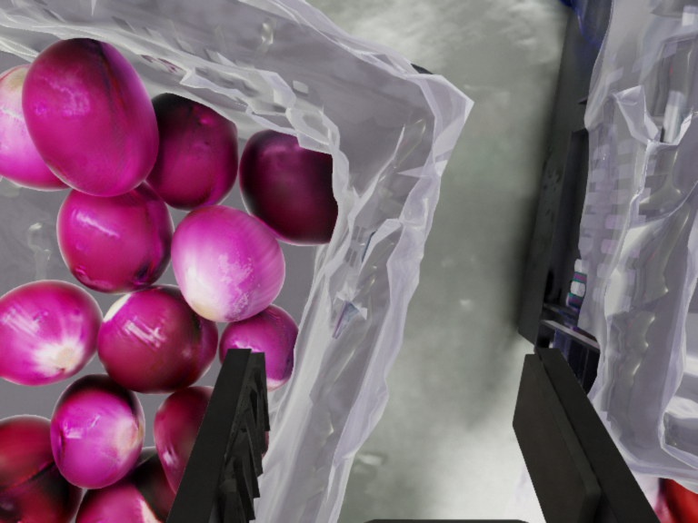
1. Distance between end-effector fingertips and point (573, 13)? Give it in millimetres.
Approximately 403 mm.
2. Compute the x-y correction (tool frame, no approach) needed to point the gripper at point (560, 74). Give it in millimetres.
Right: 159 mm and up: 24 mm.
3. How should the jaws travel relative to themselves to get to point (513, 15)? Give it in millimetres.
Right: 121 mm, up: 65 mm and forward: 370 mm.
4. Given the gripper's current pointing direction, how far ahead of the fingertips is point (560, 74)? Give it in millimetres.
Approximately 350 mm.
